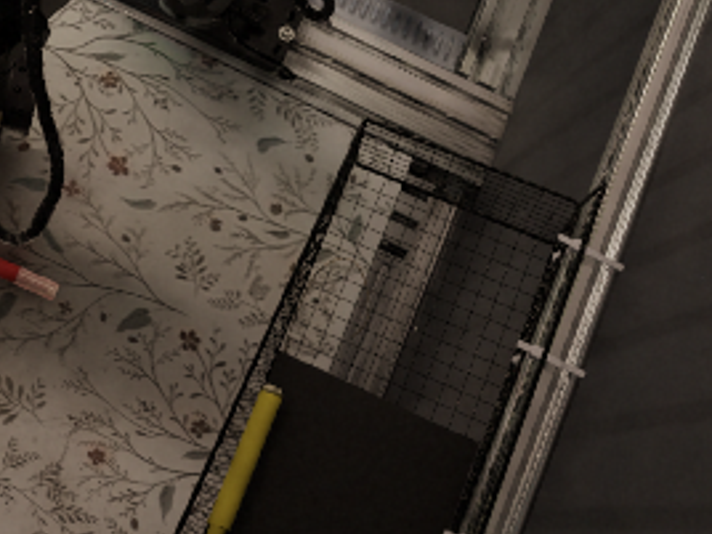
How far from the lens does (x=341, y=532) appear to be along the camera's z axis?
2.776ft

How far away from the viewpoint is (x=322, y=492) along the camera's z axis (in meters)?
0.851

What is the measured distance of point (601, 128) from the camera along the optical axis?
0.997 meters

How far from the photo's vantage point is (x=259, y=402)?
0.849m

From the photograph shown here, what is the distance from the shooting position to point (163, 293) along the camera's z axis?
1.142 m

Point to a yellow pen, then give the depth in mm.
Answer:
(237,482), 833 mm

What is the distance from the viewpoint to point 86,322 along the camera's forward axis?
111.8cm
